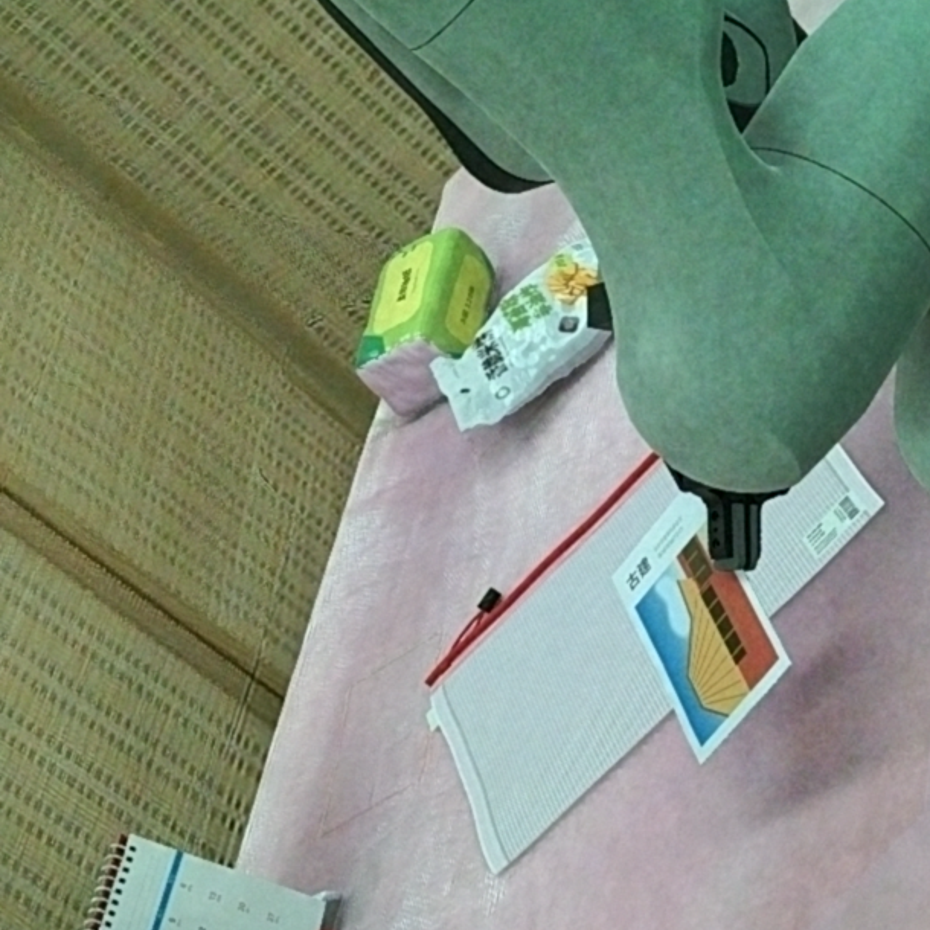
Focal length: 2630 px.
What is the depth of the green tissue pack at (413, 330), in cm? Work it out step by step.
Real size ≈ 15.9 cm
Edge pixels: (376, 394), (469, 236)
Size in pixels = √((469 - 376)² + (394 - 236)²) = 183 px
Depth = focal length × real size / size in pixels = 2630 × 15.9 / 183 = 228.5 cm
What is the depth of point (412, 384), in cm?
216.5
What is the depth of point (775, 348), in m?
1.09
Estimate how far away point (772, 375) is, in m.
1.09
